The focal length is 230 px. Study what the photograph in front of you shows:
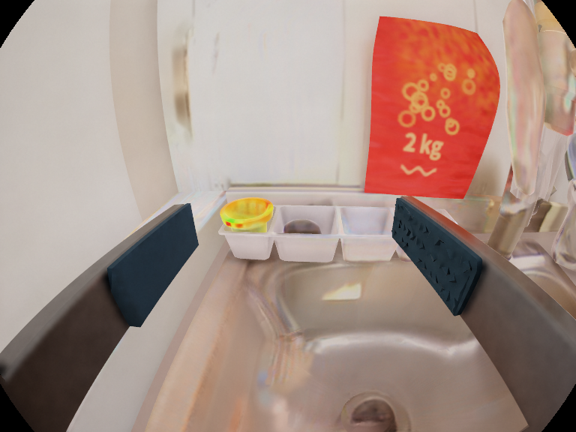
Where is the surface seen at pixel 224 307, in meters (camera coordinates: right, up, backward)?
(-0.066, -0.095, -0.220)

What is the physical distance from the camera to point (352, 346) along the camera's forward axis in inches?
12.97

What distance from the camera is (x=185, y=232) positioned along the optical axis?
86 mm

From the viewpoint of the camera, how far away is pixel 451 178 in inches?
10.06

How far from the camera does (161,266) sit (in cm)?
6.6

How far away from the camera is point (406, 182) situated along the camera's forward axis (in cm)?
27.8

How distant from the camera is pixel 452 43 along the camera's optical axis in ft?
0.52

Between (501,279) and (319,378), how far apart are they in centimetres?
34.6

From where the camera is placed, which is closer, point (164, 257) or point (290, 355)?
point (164, 257)

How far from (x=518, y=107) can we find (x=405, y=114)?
175 millimetres

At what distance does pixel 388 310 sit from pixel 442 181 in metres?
0.21

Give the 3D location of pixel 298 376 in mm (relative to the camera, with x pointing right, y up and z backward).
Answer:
(17, -246, -293)

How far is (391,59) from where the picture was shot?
0.640ft

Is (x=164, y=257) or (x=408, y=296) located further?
(x=408, y=296)

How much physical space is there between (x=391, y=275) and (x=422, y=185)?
0.13 metres

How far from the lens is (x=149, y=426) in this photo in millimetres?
98
